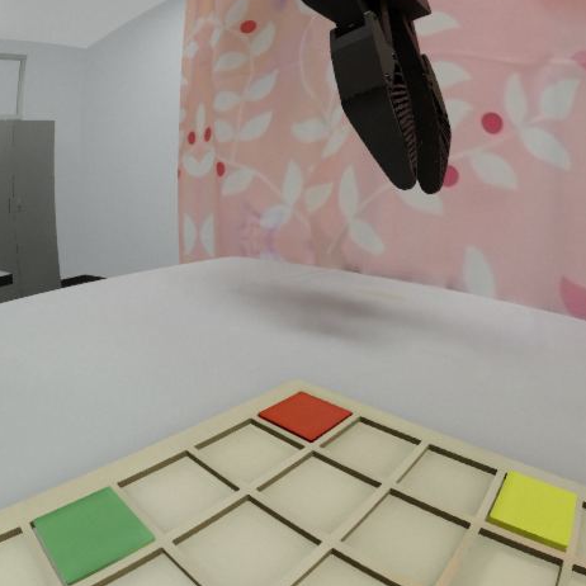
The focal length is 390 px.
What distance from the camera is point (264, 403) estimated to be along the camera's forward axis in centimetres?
14.6

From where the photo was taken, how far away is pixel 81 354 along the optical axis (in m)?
0.20

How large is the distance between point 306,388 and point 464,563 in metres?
0.10

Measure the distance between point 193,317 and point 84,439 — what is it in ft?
0.51

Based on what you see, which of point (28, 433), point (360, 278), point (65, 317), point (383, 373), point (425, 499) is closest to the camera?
point (425, 499)

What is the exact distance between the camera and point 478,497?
3.75 inches

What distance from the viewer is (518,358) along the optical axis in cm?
21.5

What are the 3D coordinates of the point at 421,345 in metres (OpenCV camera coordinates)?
(0.080, 0.031, 0.231)

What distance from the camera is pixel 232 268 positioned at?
483 millimetres

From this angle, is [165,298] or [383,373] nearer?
[383,373]

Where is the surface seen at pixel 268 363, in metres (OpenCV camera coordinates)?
(-0.013, 0.036, 0.197)

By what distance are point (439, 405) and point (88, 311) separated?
0.27 meters

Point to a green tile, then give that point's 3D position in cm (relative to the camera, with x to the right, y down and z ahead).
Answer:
[91, 546], at (-4.8, 5.8, 6.9)

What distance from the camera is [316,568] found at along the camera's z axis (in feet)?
0.24

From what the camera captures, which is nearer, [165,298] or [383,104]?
[383,104]

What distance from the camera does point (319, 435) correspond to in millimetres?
123

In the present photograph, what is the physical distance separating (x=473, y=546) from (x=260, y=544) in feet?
0.18

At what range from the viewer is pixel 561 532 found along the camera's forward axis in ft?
0.24
